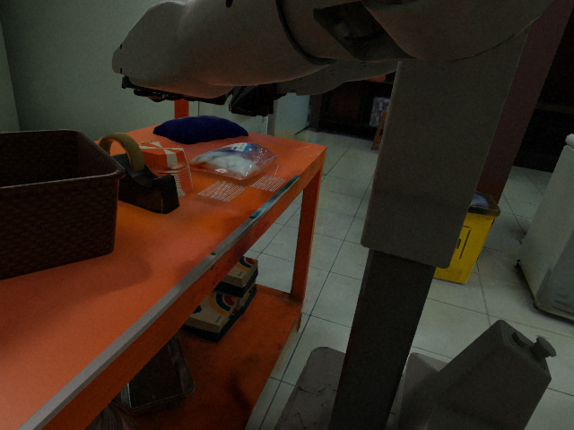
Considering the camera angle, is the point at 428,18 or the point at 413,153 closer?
the point at 428,18

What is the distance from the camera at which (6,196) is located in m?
0.464

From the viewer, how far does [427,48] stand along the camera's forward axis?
0.802ft

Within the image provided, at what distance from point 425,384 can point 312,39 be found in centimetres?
85.3

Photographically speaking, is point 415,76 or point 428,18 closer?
point 428,18

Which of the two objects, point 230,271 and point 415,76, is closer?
point 415,76

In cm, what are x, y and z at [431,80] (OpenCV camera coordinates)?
(20.9, -19.5, 55.9)

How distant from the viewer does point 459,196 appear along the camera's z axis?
1.973 feet

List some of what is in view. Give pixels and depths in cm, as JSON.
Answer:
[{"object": "printed box", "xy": [220, 286], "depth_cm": 144.6}]

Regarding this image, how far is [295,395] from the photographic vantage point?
1.062m

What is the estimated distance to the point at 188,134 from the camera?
118.6 cm

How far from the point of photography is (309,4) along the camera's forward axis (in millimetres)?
266

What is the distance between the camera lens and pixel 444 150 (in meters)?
0.586

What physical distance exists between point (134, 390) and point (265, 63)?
1.097 metres

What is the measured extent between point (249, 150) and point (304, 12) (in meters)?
0.769

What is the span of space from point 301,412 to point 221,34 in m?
0.959

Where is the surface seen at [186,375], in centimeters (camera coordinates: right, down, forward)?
(-29.5, 47.4, 114.2)

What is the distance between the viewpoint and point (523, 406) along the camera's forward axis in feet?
2.426
